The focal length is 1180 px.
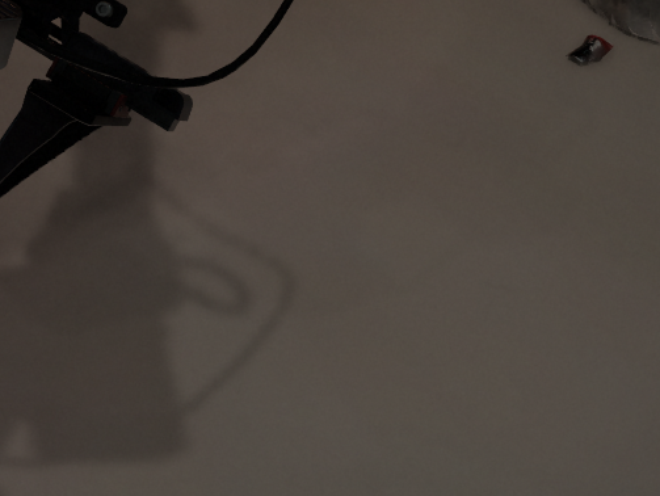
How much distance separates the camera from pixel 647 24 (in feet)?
3.285

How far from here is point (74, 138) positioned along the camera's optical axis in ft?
1.681

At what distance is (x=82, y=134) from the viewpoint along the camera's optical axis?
513 mm

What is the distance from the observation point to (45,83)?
467 mm

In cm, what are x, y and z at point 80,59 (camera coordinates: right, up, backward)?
(-9.2, 6.9, -43.5)

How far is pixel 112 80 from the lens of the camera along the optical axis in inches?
19.00

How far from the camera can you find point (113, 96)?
47.8 cm

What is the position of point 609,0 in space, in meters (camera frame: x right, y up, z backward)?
(0.241, 0.213, -1.009)

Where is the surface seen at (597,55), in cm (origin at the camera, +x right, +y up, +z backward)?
(21.7, 15.5, -94.8)

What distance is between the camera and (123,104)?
1.584 feet

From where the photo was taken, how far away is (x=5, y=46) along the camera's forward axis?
1.332 ft

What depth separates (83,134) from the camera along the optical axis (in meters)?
0.513

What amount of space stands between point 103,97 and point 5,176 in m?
0.052

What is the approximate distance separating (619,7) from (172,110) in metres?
0.623
